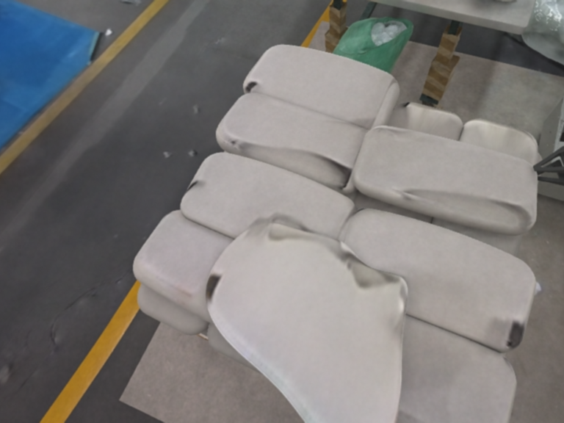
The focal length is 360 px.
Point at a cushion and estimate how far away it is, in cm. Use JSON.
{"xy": [488, 205], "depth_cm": 84.8}
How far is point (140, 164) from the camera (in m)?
2.138
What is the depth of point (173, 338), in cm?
169.4
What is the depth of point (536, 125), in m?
2.039
